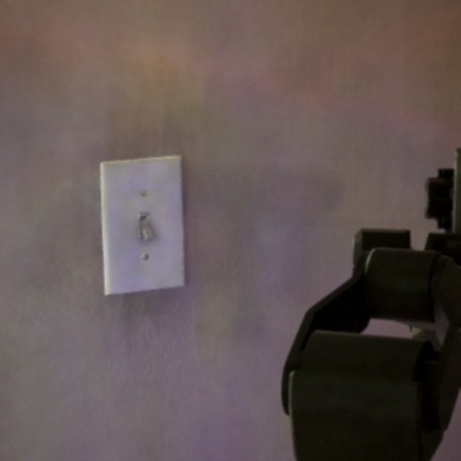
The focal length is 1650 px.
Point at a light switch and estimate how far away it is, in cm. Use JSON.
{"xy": [154, 184], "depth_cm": 153.7}
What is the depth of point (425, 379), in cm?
82.7
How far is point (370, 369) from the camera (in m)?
0.826
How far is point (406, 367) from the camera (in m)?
0.821
